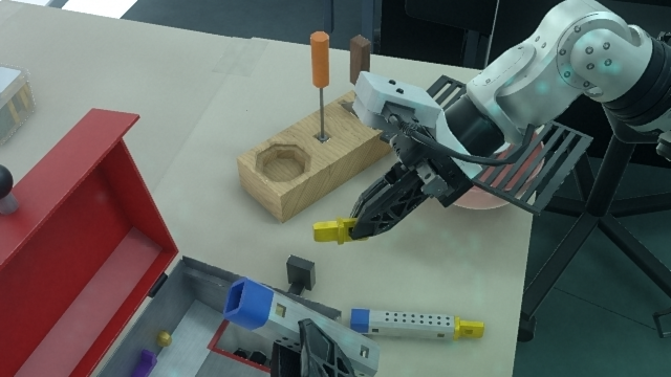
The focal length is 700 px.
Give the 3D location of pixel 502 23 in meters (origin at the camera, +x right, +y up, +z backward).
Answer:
(0.391, 0.386, -1.632)

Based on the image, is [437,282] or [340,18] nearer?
[437,282]

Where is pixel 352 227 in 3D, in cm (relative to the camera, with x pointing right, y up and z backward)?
(1.4, -3.2, -56.2)

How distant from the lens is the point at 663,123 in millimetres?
517

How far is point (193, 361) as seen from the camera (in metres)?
0.56

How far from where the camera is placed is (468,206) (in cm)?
68.8

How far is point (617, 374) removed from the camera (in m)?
1.44

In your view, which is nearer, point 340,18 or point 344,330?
point 344,330

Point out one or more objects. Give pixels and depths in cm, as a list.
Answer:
- light grey tube (254, 313): 33.5 cm
- scraper (358, 46): 68.0 cm
- yellow plug (324, 229): 54.8 cm
- grate (546, 148): 69.2 cm
- perforated grey tube (389, 326): 60.5 cm

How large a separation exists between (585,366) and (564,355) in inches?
1.78

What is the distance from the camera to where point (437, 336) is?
24.00 inches

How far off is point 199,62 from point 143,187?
16.71 inches

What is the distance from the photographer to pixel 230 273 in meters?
0.54

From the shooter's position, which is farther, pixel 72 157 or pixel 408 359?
pixel 408 359

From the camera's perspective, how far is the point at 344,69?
2.884 feet

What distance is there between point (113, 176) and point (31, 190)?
0.327ft

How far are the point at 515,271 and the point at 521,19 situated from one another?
1090 millimetres

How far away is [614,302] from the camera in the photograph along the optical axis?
1554 millimetres
